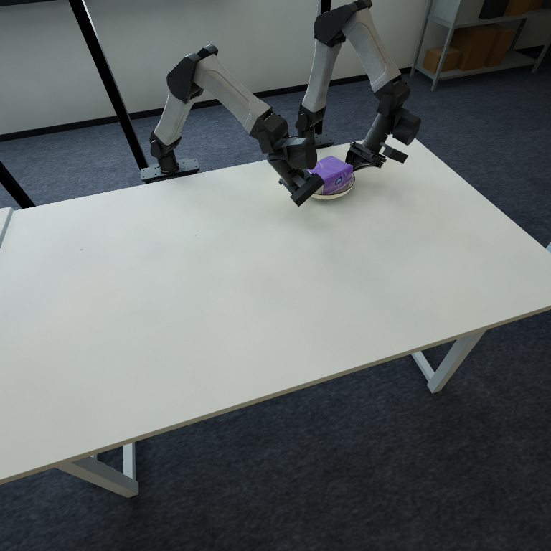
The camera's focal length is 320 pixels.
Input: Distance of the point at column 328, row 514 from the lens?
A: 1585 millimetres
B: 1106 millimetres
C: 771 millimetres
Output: B: 1106 millimetres
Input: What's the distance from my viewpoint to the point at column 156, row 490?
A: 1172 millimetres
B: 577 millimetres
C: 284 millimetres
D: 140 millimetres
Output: A: 1172 millimetres
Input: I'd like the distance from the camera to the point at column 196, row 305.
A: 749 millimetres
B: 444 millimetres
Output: A: 749 millimetres
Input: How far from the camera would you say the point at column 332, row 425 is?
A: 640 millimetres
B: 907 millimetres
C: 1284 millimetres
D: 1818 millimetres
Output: C: 1284 millimetres
